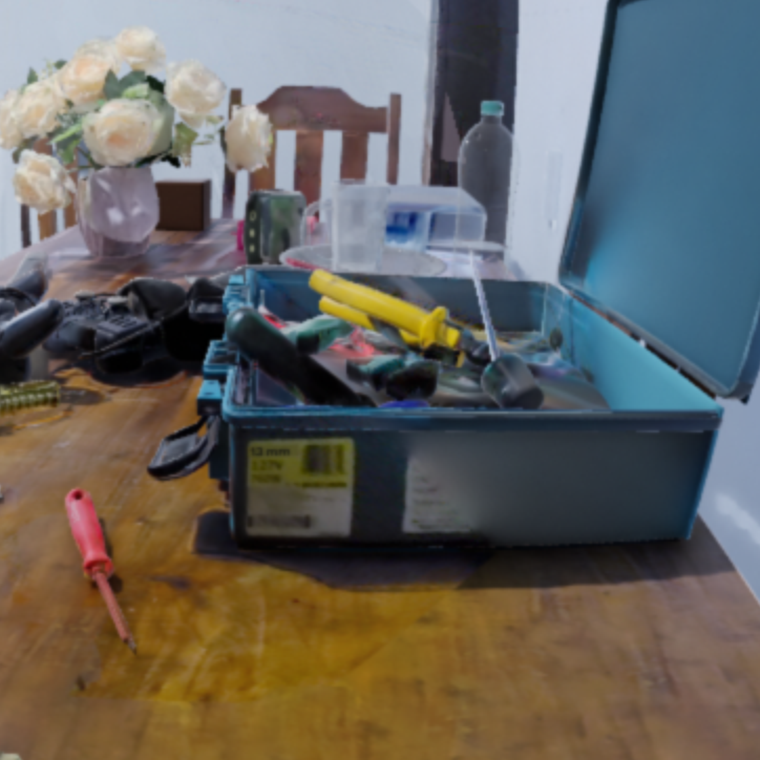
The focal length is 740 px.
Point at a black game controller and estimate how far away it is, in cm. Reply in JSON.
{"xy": [127, 334], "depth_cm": 65.2}
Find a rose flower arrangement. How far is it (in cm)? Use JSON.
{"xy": [131, 133], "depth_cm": 92.1}
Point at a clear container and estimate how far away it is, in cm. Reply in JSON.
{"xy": [477, 202], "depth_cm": 98.1}
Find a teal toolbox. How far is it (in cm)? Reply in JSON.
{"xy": [628, 448], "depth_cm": 38.3}
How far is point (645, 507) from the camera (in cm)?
39.6
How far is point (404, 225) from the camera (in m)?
1.193
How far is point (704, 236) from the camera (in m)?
0.437
